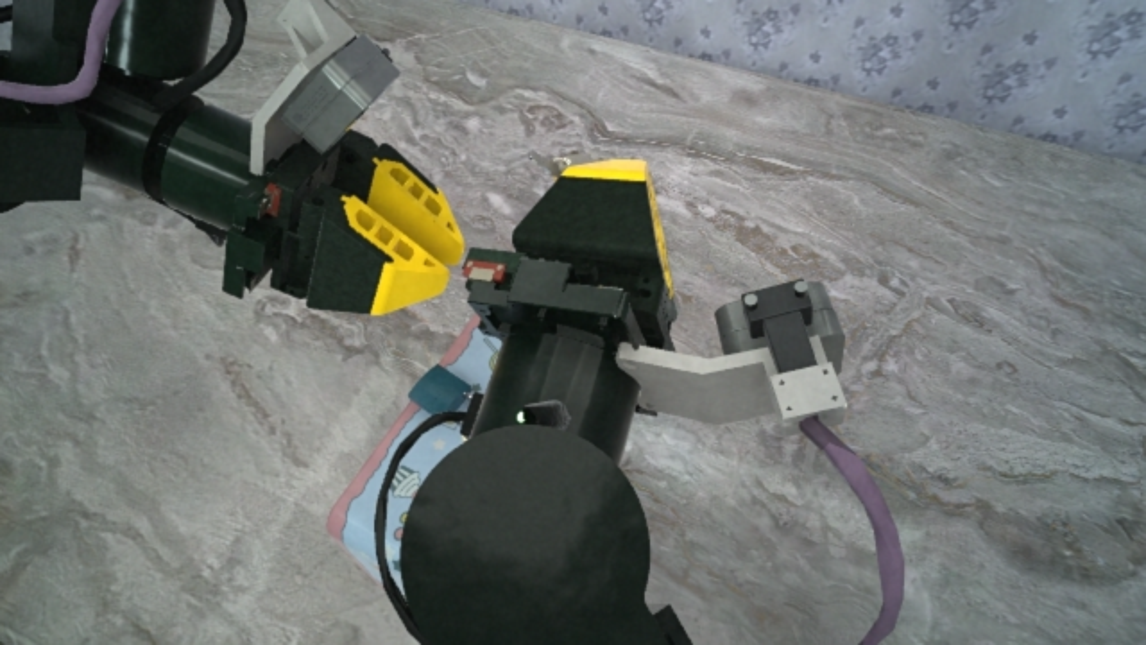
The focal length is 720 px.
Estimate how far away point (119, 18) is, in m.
0.315
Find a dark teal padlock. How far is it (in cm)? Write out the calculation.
Location: (444, 393)
Edge pixels: (420, 380), (460, 406)
Size in the image = sqrt((460 - 420)**2 + (406 - 380)**2) = 48 px
Physical size ~ 2.6 cm
Distance from the camera = focal length * physical size / size in the image = 720 * 2.6 / 48 = 39.0 cm
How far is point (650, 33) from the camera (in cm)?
79.1
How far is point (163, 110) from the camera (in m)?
0.343
